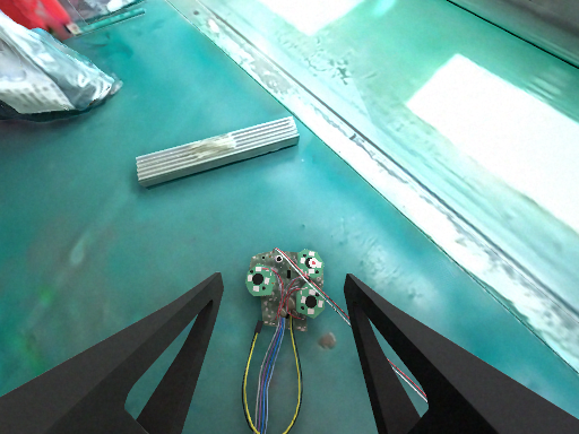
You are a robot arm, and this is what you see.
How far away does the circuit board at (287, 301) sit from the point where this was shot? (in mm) ~120 mm
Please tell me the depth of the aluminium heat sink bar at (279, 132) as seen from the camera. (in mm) ~158 mm
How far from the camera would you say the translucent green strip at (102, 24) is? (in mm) ~218 mm
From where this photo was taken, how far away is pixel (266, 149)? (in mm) ~159 mm
